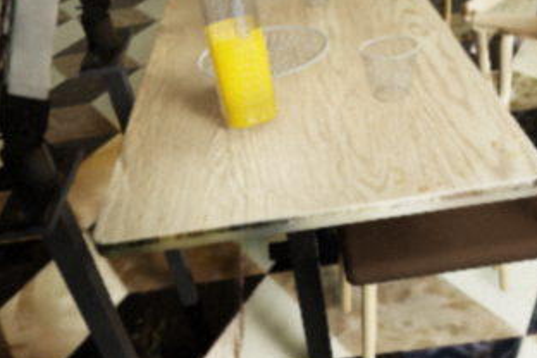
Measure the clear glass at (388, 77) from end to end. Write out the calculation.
True size ≈ 10.7 cm
Endpoints: (388, 36), (388, 101)
Size in pixels = 101 - 36 = 65 px
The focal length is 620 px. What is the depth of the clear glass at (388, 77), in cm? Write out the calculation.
Depth = focal length * true size / size in pixels = 620 * 10.7 / 65 = 102.1 cm
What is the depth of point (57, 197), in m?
0.878
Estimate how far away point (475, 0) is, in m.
1.223
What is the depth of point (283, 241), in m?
1.917
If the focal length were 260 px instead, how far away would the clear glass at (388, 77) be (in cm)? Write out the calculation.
Depth = focal length * true size / size in pixels = 260 * 10.7 / 65 = 42.8 cm
